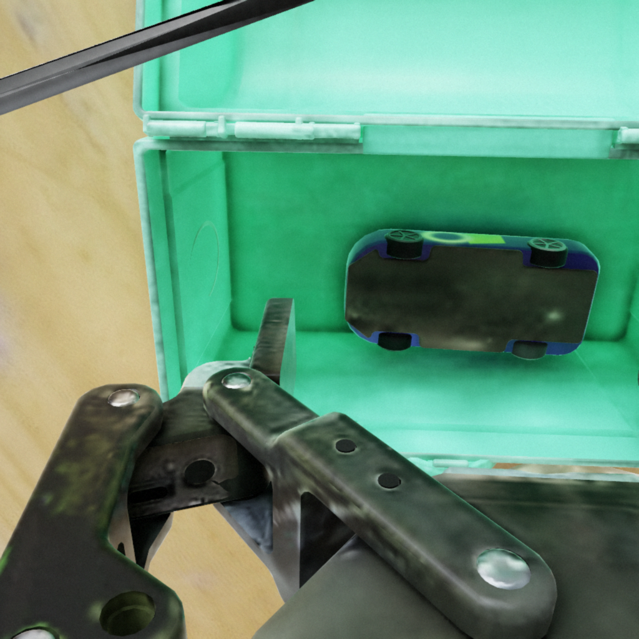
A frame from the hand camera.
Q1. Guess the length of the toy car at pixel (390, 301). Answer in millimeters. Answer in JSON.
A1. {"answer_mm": 67}

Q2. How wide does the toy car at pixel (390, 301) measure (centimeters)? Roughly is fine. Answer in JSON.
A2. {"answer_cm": 3}

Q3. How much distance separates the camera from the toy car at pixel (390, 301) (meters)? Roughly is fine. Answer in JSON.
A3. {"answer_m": 0.18}

